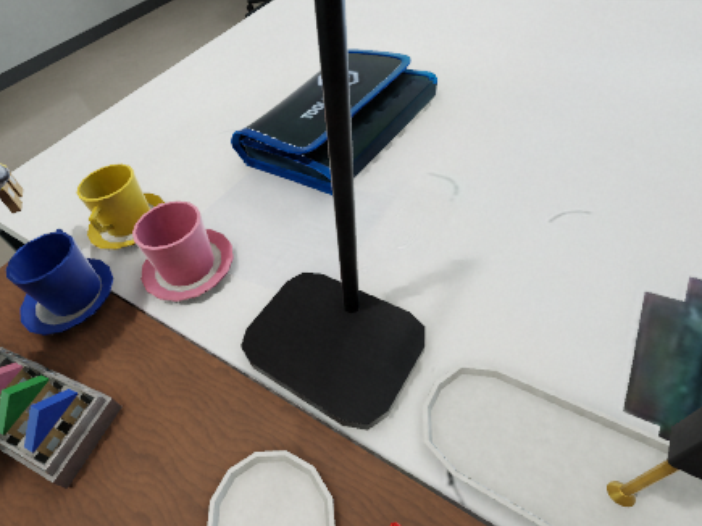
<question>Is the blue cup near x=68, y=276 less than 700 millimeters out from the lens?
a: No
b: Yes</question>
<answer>b: Yes</answer>
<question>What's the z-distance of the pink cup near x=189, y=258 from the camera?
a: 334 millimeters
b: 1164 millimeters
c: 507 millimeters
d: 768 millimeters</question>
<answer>a: 334 millimeters</answer>
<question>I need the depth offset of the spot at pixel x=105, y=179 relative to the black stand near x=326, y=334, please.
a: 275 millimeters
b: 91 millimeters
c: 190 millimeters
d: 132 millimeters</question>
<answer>b: 91 millimeters</answer>
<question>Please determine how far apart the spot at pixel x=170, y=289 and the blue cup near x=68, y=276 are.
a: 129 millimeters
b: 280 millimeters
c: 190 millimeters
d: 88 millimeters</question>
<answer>d: 88 millimeters</answer>
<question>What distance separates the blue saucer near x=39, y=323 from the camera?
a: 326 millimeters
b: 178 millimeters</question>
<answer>a: 326 millimeters</answer>
